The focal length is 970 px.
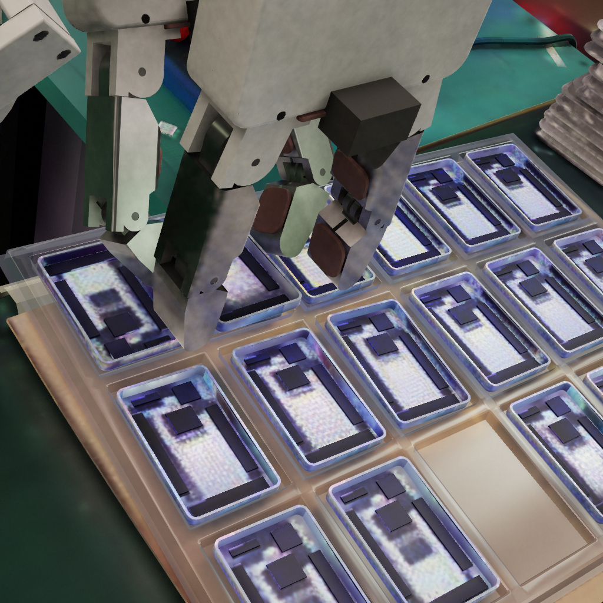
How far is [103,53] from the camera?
554 millimetres

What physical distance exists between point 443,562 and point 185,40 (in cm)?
56.2

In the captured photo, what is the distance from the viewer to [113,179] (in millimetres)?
541

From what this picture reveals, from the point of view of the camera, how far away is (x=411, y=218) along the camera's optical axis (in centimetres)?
80.0

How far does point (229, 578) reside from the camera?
535 mm

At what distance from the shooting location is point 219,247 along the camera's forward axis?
496 mm

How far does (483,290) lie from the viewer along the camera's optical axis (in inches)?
29.64

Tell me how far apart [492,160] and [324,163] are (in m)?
0.303

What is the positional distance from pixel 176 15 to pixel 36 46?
24.8 centimetres

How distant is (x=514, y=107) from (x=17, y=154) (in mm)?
589

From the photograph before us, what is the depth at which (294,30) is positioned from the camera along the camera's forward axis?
409 millimetres

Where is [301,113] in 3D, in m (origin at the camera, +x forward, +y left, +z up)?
(0.455, 0.000, 0.088)

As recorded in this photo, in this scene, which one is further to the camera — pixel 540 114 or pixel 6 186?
pixel 6 186

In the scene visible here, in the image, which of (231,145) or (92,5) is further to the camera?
(92,5)

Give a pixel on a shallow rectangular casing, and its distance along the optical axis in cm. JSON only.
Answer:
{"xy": [294, 400], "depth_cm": 63.8}

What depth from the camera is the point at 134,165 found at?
54.7cm

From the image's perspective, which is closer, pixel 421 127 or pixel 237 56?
pixel 237 56

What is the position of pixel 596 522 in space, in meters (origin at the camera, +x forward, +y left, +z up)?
(0.634, -0.194, -0.145)
